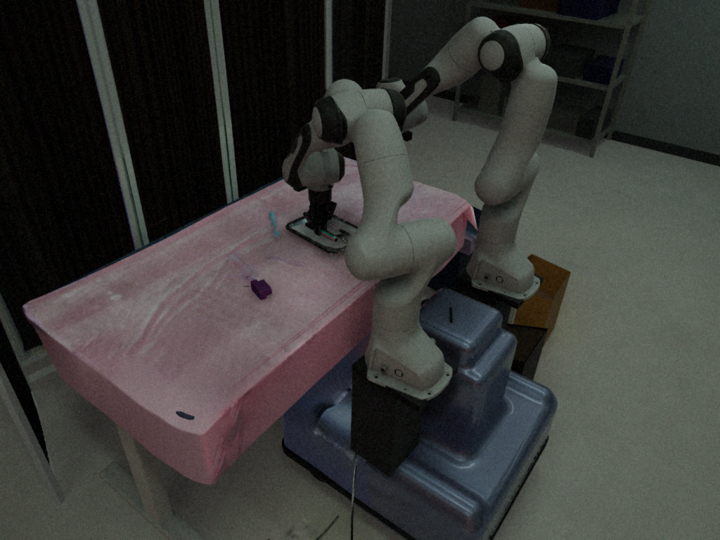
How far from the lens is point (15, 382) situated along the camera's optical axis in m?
1.725

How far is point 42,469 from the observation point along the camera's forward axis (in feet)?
5.737

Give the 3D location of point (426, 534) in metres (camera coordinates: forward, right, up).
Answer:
(1.572, 0.187, -0.741)

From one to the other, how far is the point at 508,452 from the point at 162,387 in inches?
38.84

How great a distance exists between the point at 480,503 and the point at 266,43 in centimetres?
182.3

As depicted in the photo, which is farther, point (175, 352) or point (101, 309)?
point (101, 309)

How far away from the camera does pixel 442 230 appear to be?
1204 mm

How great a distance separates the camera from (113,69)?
1.795 meters

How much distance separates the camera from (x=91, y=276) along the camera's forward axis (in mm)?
1671

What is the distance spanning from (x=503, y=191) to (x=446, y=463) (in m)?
0.779

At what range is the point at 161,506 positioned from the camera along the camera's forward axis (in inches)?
68.84

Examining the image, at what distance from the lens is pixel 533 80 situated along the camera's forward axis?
133.6 cm

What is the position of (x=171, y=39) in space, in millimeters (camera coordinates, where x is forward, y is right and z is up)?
(1968, -664, 812)

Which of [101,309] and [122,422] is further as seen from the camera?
[101,309]

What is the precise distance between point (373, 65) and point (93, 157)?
1.431 meters

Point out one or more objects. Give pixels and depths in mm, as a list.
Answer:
- metal tray (325, 248): 1841 mm

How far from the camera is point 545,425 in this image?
1.757m

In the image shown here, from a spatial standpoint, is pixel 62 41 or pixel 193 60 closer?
pixel 62 41
